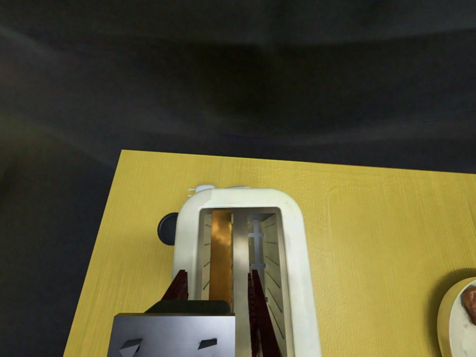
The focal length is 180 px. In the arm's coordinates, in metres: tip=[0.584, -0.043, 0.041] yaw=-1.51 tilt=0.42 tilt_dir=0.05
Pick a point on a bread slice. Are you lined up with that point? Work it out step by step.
Bread slice: pixel (221, 245)
Spot straight below the gripper: (219, 282)
Offset right in the image ≈ 0.000 m
Offset up in the image ≈ 0.026 m
Image right, in the arm's axes = (cos(yaw), sin(yaw)) = (cos(-1.51), sin(-1.51)) = (0.061, -0.998)
Image up, in the arm's axes = (-sin(yaw), cos(yaw)) = (0.998, 0.061)
Move = offset right × image right + offset up × image up = 0.000 × (0.061, -0.998) + 0.026 × (0.998, 0.061) = (0.026, 0.002) m
Goal = tip + move = (0.584, -0.043) + (0.026, 0.002) = (0.610, -0.041) m
Length of the move = √(0.026² + 0.002²) = 0.026 m
Lined up (within 0.02 m)? 0.026 ≥ 0.02, so no
